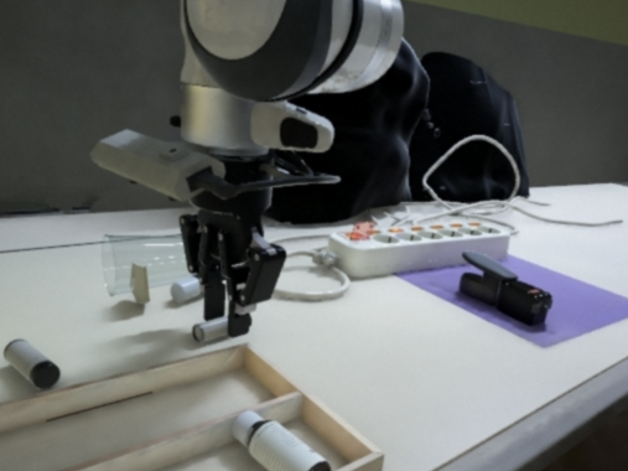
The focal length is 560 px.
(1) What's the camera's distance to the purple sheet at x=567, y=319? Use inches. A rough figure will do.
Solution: 27 in
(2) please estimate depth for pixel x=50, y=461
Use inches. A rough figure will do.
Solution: 14 in
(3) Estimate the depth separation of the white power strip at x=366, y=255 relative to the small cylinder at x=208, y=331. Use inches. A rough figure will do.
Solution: 8 in
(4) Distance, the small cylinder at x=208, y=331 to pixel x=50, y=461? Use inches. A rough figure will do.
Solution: 8 in
